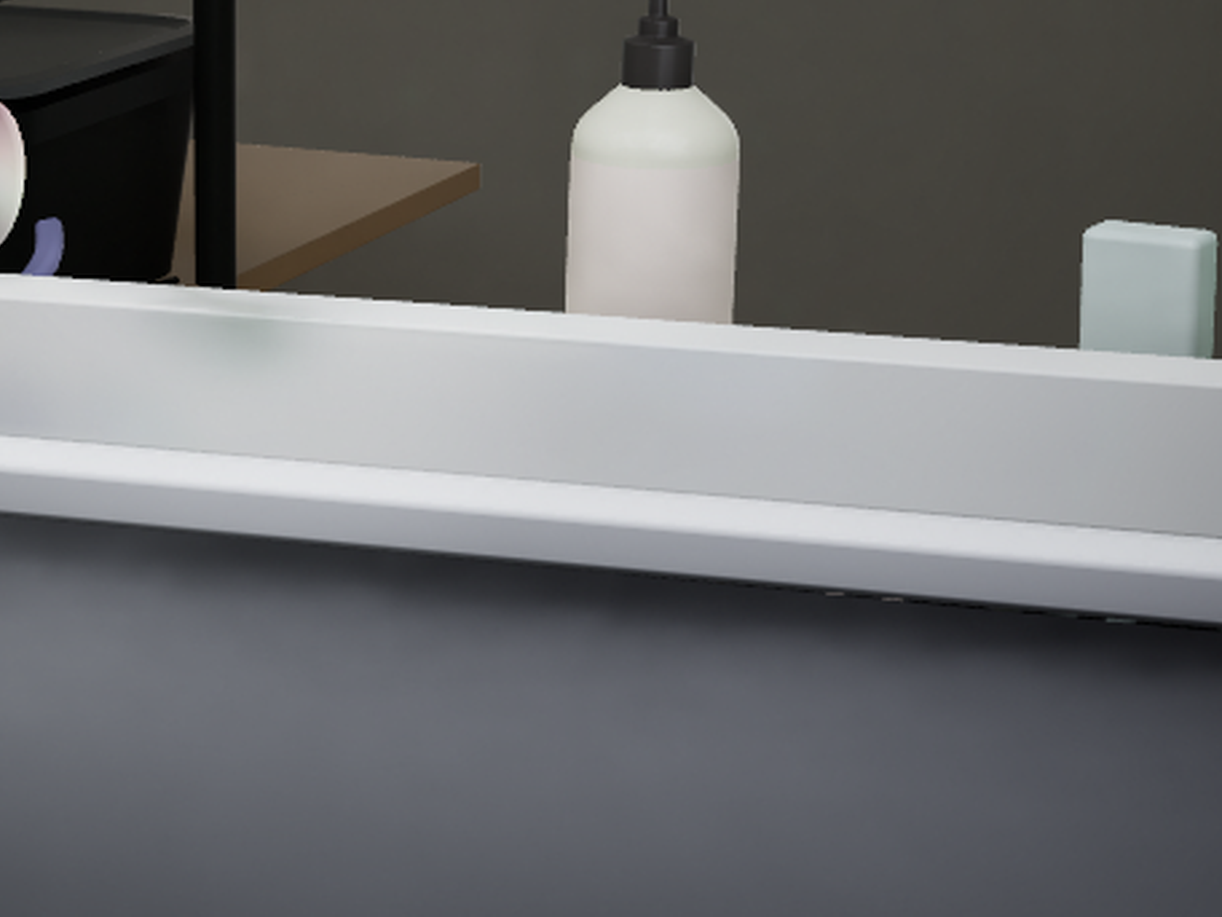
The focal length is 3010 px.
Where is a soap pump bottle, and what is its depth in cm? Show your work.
Location: (665, 197)
Edges: (579, 122), (733, 129)
Size in pixels = sqrt((733 - 579)**2 + (129 - 122)**2) = 154 px
True size ~ 5.7 cm
Distance from the camera = focal length * true size / size in pixels = 3010 * 5.7 / 154 = 111.4 cm
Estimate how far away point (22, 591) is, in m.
1.11
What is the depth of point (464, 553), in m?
1.05
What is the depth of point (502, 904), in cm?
109.3
